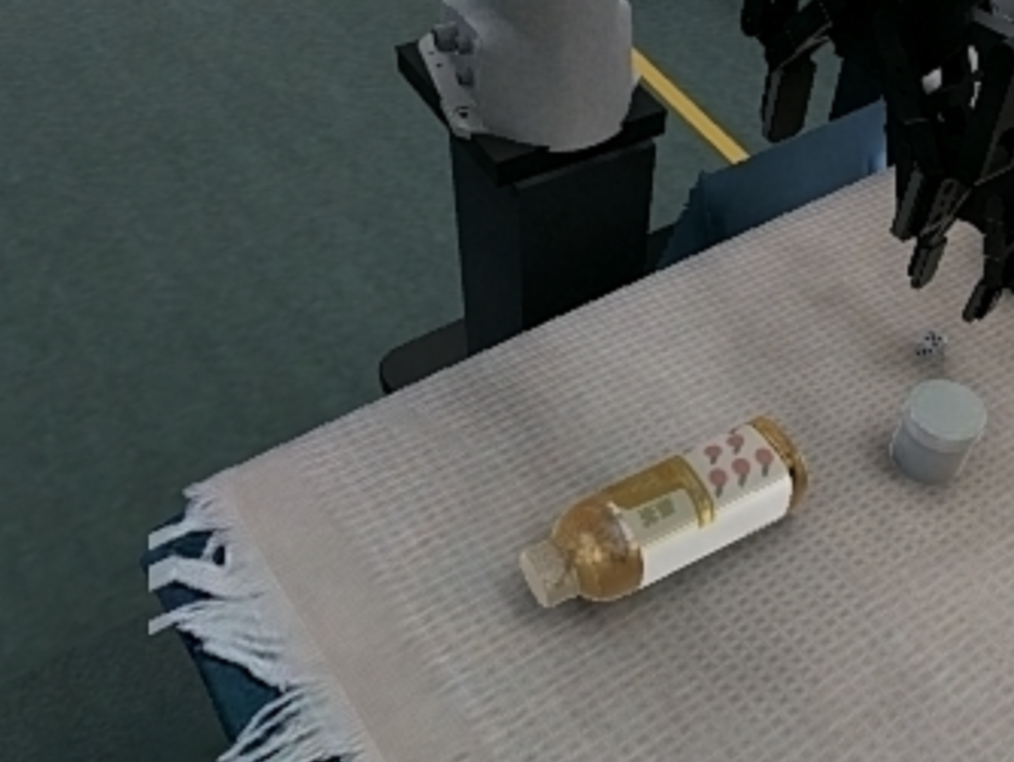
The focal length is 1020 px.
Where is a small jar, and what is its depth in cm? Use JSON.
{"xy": [903, 453], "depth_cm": 67.6}
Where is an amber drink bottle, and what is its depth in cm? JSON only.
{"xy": [702, 511], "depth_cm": 59.2}
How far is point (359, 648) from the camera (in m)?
0.58
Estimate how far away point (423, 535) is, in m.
0.64
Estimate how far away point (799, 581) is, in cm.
62.9
